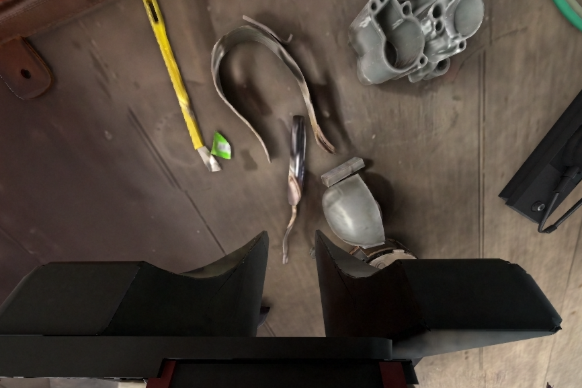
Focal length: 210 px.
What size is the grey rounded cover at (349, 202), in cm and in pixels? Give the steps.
Actual span ≈ 10.8 cm
Opposite edges: (336, 167), (366, 248)
Span in the image = √((366 − 336)² + (248 − 167)²) = 86 px
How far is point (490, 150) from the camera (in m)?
0.282
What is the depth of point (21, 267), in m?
0.249
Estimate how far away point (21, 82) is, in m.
0.185
